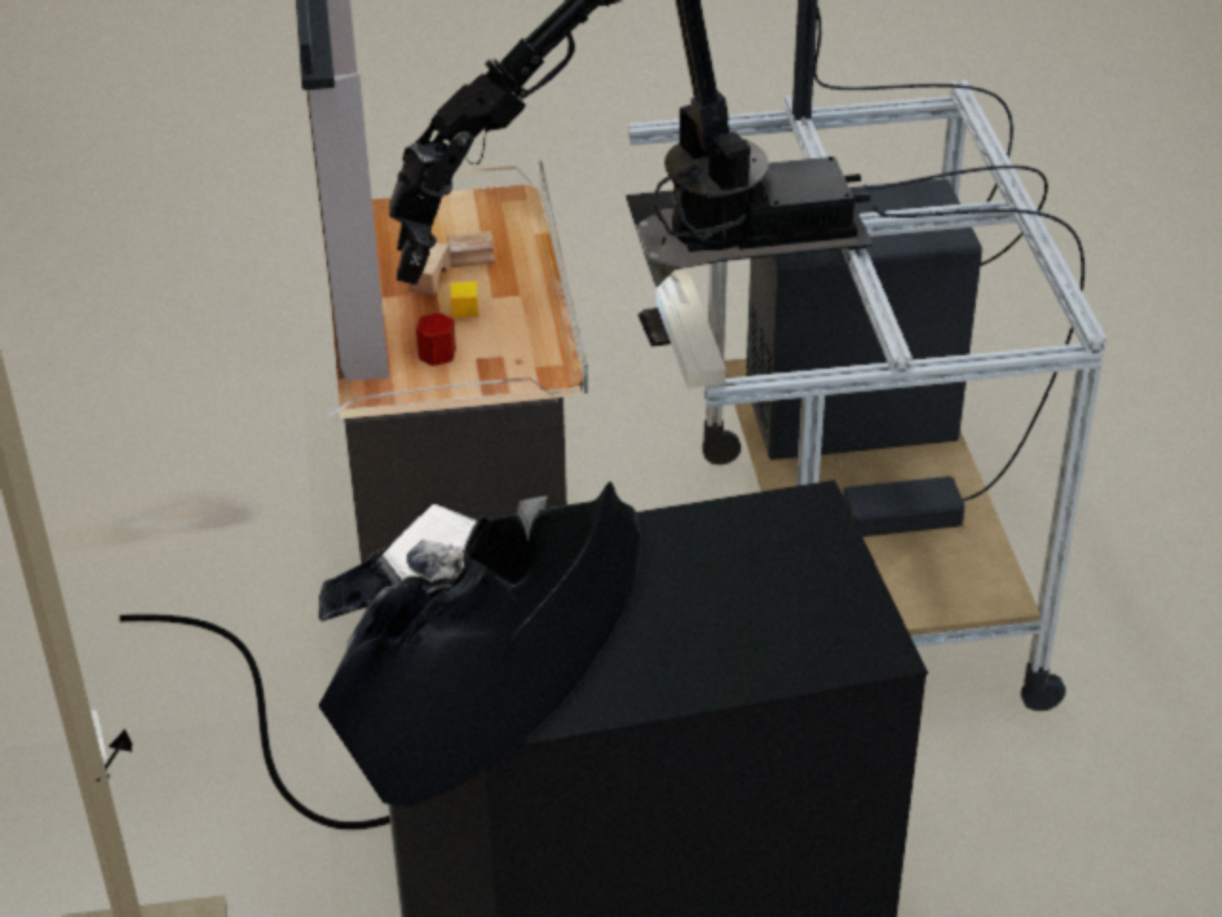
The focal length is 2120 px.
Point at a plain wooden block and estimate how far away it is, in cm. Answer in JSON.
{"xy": [474, 253], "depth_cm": 238.1}
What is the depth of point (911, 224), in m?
2.443
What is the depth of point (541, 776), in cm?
190.2
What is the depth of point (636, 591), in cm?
201.2
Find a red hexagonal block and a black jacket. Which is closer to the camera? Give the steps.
Red hexagonal block: at (436, 341), depth ≈ 222.6 cm
Black jacket: at (405, 728), depth ≈ 185.3 cm
Compare the depths: 185.3 < 222.6
Closer: black jacket
